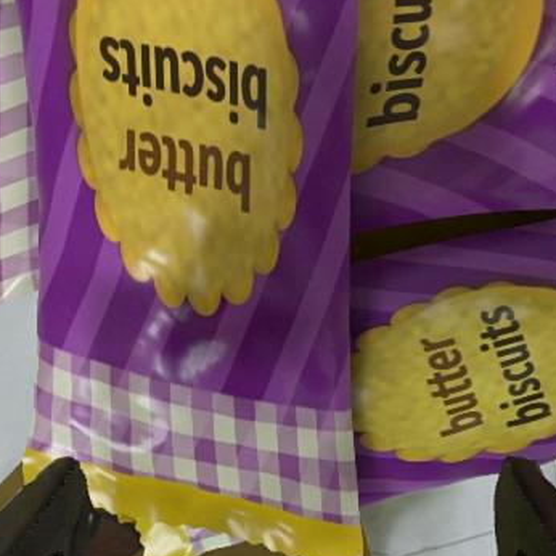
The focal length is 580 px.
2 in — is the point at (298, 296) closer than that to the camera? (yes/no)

no

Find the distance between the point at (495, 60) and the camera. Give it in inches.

5.4 in

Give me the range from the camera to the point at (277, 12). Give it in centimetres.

11.4 cm

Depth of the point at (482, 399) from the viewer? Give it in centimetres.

14.6 cm

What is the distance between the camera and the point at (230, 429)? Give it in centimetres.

12.9 cm

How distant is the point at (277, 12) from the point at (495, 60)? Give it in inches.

2.2 in

